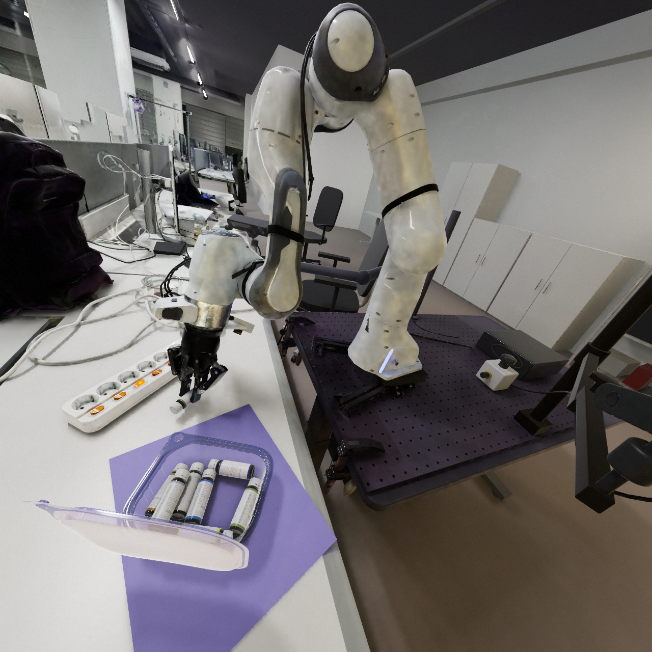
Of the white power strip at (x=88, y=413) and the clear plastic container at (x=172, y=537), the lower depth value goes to the clear plastic container.
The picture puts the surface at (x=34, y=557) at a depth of 13.2 in.
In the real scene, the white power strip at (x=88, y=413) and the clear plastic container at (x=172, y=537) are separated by 15.7 in, point to point.
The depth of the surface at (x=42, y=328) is 27.2 in.
